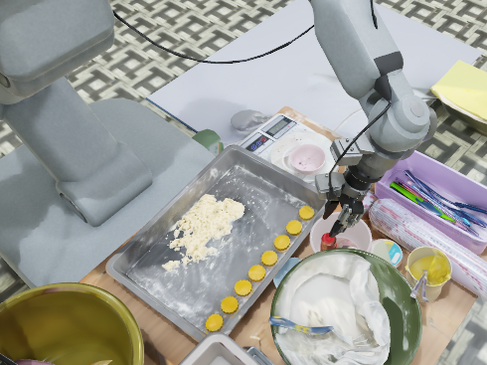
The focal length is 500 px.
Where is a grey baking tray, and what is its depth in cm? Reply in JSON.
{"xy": [152, 268], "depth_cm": 108.0}
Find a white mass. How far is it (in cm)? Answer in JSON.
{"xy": [331, 276], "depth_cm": 96.7}
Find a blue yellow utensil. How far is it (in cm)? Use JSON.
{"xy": [311, 331], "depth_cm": 89.2}
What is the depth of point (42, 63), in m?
0.779
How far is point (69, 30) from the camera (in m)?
0.785
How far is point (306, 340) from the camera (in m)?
0.894
